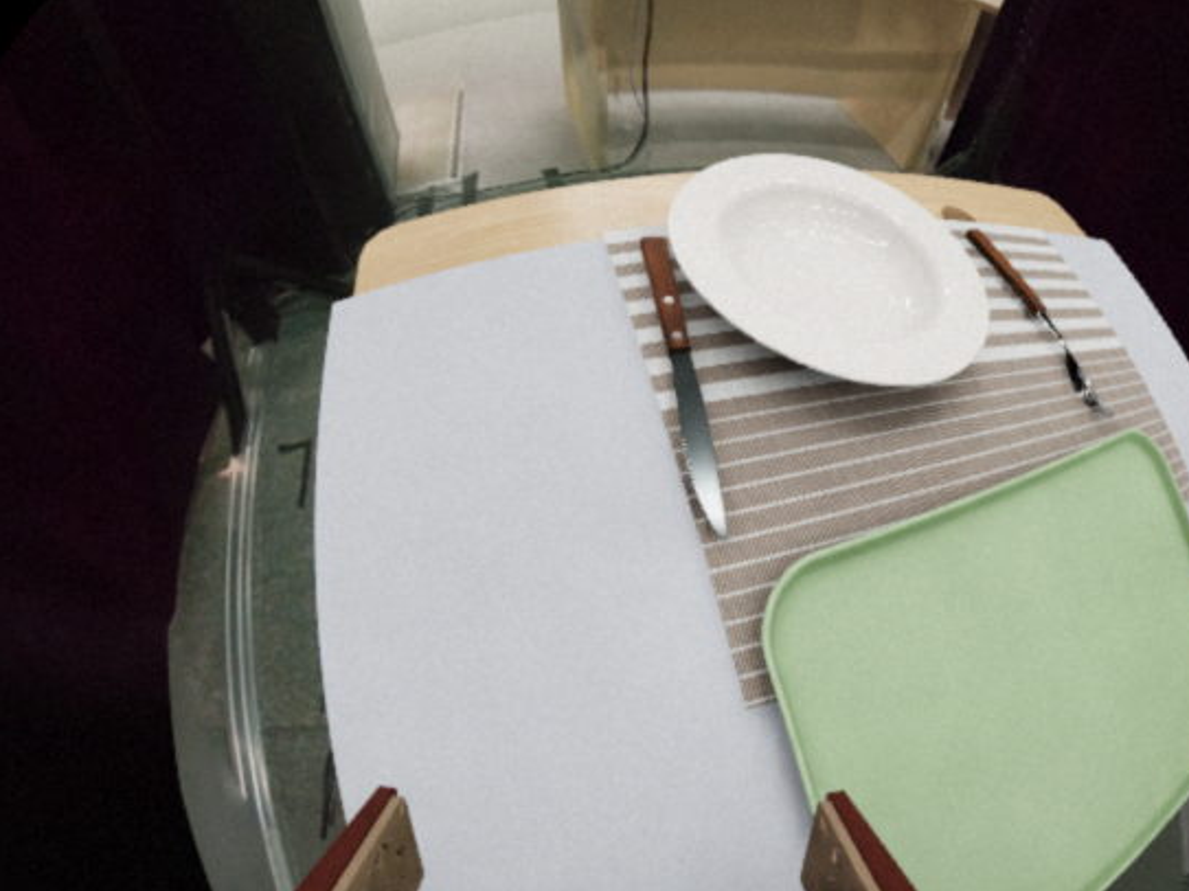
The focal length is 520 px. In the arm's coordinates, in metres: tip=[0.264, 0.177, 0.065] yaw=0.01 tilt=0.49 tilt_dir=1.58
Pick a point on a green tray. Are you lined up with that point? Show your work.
Green tray: pixel (970, 709)
Where the gripper would land: (618, 767)
Error right in the image: about 0.176 m
Error up in the image: about 0.011 m
Image right, in the arm's axes = (cos(yaw), sin(yaw)) = (cos(0.01), sin(0.01)) = (1.000, 0.010)
Image up, in the arm's axes = (-sin(yaw), cos(yaw)) = (-0.010, 1.000)
Move = error right * image right + error up * image up = 0.176 * (1.000, 0.010) + 0.011 * (-0.010, 1.000) = (0.176, 0.013) m
New position = tip + move = (0.264, 0.177) + (0.176, 0.013) = (0.440, 0.190) m
Distance to move = sqrt(0.176^2 + 0.013^2) = 0.176 m
Lined up (within 0.02 m)? 0.176 >= 0.02, so no
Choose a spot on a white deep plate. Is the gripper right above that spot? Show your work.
White deep plate: pixel (825, 290)
Where the gripper would land: (618, 767)
Error right in the image: about 0.131 m
Error up in the image: about 0.268 m
Image right, in the arm's axes = (cos(yaw), sin(yaw)) = (cos(0.01), sin(0.01)) = (1.000, 0.010)
Image up, in the arm's axes = (-sin(yaw), cos(yaw)) = (-0.010, 1.000)
Move = error right * image right + error up * image up = 0.131 * (1.000, 0.010) + 0.268 * (-0.010, 1.000) = (0.128, 0.269) m
New position = tip + move = (0.264, 0.177) + (0.128, 0.269) = (0.392, 0.446) m
Distance to move = sqrt(0.128^2 + 0.269^2) = 0.298 m
Lined up (within 0.02 m)? 0.298 >= 0.02, so no
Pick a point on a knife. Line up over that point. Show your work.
Knife: pixel (705, 479)
Where the gripper would land: (618, 767)
Error right in the image: about 0.041 m
Error up in the image: about 0.135 m
Image right, in the arm's axes = (cos(yaw), sin(yaw)) = (cos(0.01), sin(0.01)) = (1.000, 0.010)
Image up, in the arm's axes = (-sin(yaw), cos(yaw)) = (-0.010, 1.000)
Move = error right * image right + error up * image up = 0.041 * (1.000, 0.010) + 0.135 * (-0.010, 1.000) = (0.040, 0.135) m
New position = tip + move = (0.264, 0.177) + (0.040, 0.135) = (0.304, 0.312) m
Distance to move = sqrt(0.040^2 + 0.135^2) = 0.141 m
Already lined up (within 0.02 m)? 0.141 >= 0.02, so no
